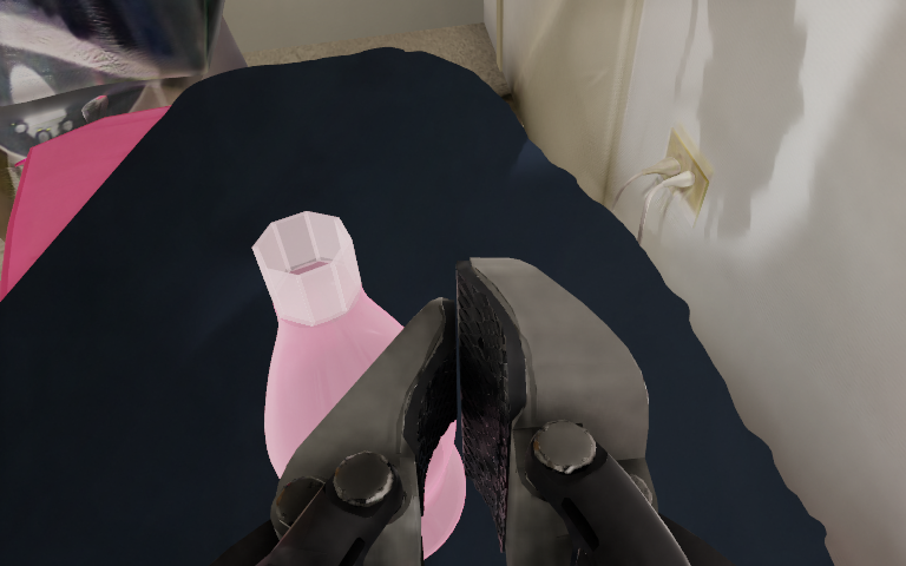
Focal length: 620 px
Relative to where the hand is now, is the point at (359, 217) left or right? With the gripper as reference, the point at (359, 217) sits to the left.
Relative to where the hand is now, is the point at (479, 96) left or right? With the gripper as reference, the point at (479, 96) sits to the right.
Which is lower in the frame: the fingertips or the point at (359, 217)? The fingertips are lower in the frame.
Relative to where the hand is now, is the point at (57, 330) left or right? With the gripper as reference, the point at (57, 330) sits to the left.
